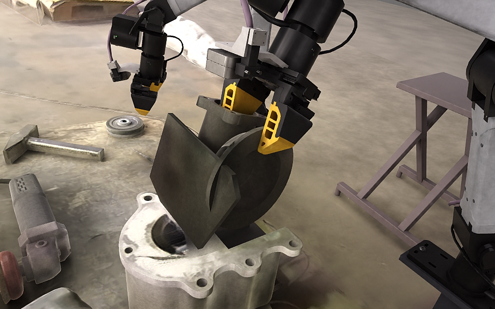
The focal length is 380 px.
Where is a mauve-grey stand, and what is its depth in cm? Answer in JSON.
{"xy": [440, 83], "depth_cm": 95.7}
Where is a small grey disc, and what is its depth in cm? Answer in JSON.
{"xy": [115, 125], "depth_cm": 101.4}
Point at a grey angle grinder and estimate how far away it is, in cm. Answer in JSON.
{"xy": [38, 247], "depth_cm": 57.0}
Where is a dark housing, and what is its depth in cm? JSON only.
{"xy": [225, 145], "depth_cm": 44.8}
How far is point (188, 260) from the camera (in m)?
0.48
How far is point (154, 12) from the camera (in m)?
0.84
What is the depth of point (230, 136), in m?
0.47
